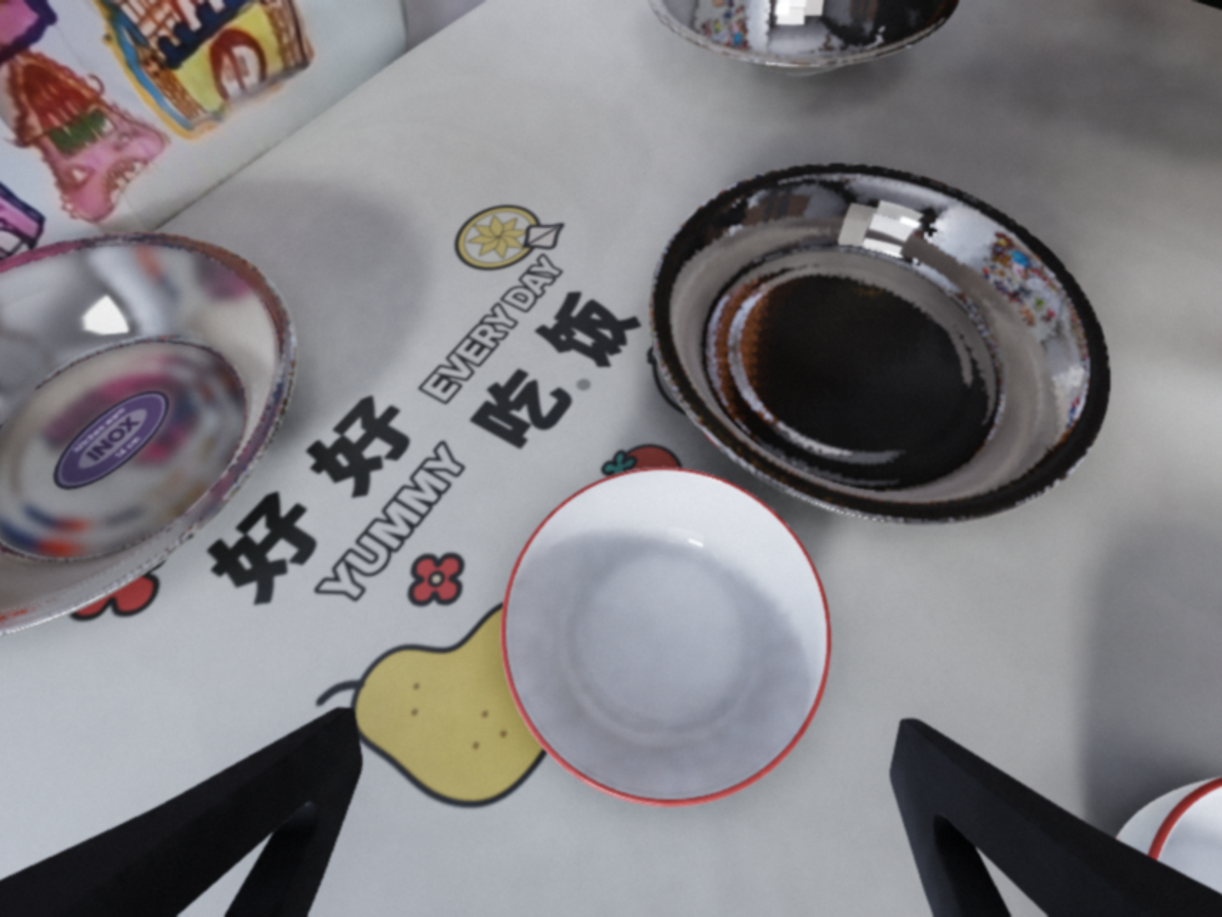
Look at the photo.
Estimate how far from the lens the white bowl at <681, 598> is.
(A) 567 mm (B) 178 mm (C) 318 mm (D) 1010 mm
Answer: (B) 178 mm
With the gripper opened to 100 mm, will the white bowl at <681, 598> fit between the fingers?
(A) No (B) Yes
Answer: (B) Yes
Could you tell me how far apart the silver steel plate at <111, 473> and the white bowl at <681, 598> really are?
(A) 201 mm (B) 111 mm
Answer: (A) 201 mm
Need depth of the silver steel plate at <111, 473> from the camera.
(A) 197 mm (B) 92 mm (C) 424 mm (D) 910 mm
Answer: (A) 197 mm
